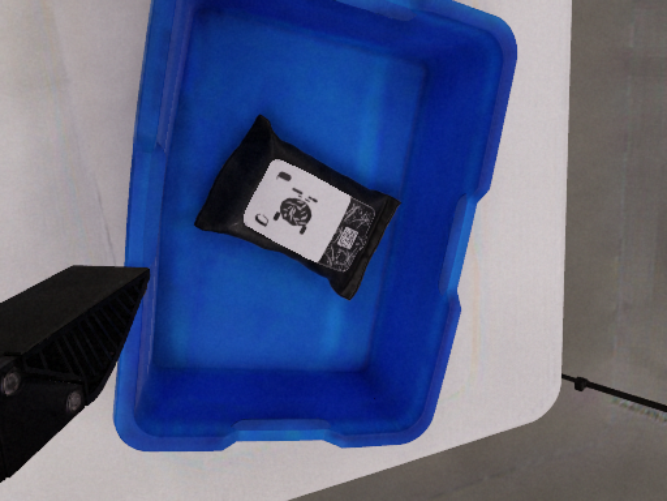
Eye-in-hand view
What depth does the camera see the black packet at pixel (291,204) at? 39.9 cm.
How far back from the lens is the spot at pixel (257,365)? 46.1 cm.
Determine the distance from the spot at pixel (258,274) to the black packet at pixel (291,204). 7.4 cm.
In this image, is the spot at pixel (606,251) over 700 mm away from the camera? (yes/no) Yes.
